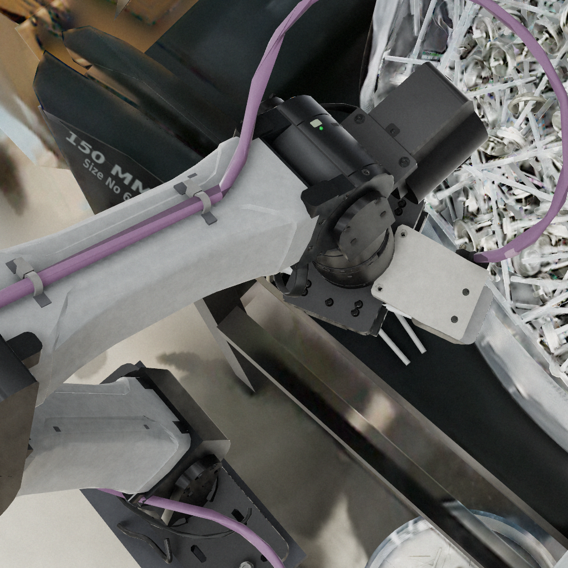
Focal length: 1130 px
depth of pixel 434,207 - 37.0in
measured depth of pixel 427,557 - 59.7in
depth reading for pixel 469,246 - 35.4in
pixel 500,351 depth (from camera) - 34.2in
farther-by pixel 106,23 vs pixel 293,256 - 23.9in
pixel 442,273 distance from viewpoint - 29.7in
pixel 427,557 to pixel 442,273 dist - 33.6in
